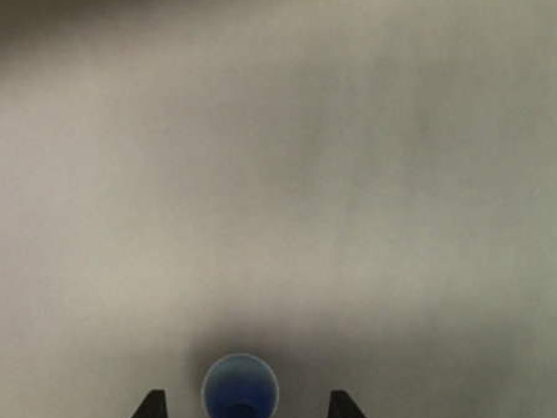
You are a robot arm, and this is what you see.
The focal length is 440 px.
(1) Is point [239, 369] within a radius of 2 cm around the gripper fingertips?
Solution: yep
